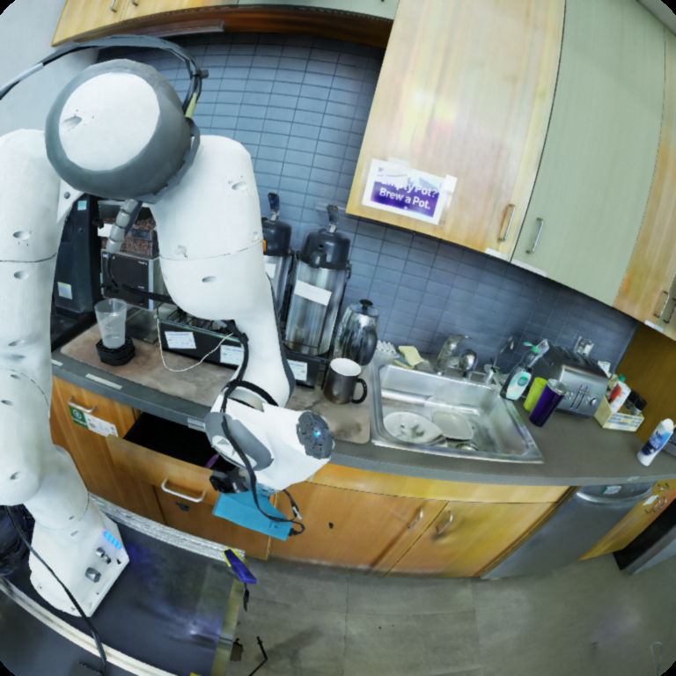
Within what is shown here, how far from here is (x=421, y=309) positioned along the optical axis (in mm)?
1174

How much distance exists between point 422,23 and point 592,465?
54.89 inches

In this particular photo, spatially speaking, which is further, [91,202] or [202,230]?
[91,202]

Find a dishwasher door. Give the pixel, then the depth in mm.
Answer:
(579, 522), 864 mm

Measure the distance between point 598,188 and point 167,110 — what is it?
103.0 centimetres

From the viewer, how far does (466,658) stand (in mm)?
782

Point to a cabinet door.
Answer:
(449,549)

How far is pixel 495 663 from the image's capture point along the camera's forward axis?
0.744 meters

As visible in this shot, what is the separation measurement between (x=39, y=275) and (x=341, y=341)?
77.8 centimetres

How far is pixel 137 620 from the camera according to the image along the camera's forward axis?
0.305 m

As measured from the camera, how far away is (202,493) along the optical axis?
60.8 cm

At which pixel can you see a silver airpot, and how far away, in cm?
(318, 249), 85.0 cm

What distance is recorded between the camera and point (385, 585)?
1.109 m

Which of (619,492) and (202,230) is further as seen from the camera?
(619,492)

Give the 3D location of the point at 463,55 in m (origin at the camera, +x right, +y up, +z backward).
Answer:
(0.310, 0.699, -0.535)

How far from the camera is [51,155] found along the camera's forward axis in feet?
0.397

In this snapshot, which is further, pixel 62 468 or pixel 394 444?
pixel 394 444

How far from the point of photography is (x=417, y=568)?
39.91 inches

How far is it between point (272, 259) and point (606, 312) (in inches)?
56.78

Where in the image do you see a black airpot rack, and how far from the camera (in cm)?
(185, 341), 83.5 cm

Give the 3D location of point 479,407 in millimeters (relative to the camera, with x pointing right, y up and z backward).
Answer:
(549, -272, -1151)
